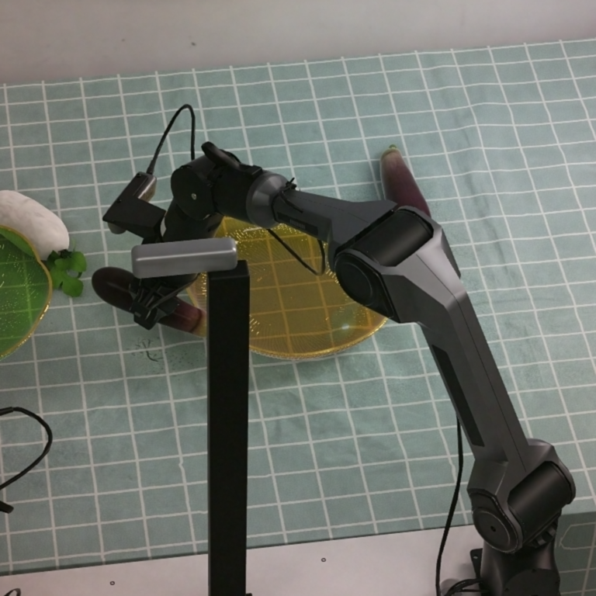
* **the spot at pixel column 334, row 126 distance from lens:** 2.91 meters
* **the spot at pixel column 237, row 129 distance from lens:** 2.90 meters
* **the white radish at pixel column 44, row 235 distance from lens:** 2.70 meters
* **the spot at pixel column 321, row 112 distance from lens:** 2.92 meters
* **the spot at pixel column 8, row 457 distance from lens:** 2.52 meters
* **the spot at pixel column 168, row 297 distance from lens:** 2.51 meters
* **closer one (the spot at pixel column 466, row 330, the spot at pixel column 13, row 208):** The spot at pixel column 466, row 330
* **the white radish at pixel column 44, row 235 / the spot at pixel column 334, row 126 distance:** 0.42 meters
